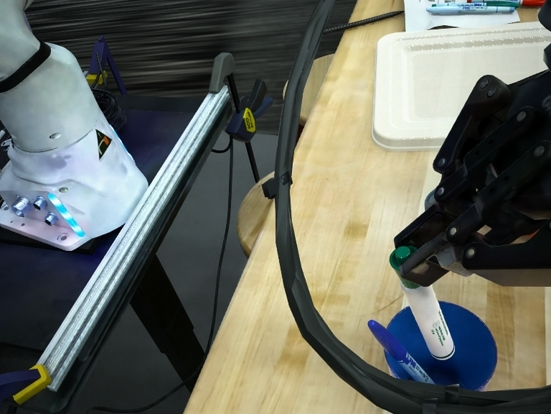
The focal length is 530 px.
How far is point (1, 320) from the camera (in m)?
0.667
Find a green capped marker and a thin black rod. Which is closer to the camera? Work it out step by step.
Green capped marker: pixel (424, 298), depth ≈ 32.3 cm
Thin black rod: pixel (360, 22), depth ≈ 93.3 cm
Compare the depths: 32.3 < 93.3
Closer: green capped marker
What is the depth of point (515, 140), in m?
0.255
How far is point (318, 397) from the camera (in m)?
0.487
